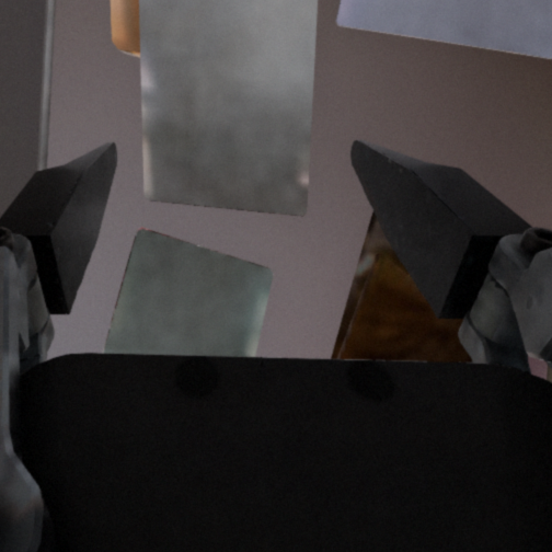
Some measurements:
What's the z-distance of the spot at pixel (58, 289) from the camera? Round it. Estimated at 3 in.
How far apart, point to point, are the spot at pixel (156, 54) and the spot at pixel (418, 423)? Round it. 5 in or so.
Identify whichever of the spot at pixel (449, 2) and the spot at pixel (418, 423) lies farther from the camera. The spot at pixel (449, 2) is the farther one.
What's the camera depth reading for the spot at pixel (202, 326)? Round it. Looks like 6 in.
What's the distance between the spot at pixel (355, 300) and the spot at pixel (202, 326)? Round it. They're about 2 in apart.
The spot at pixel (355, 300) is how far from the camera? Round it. I'd say 7 in.
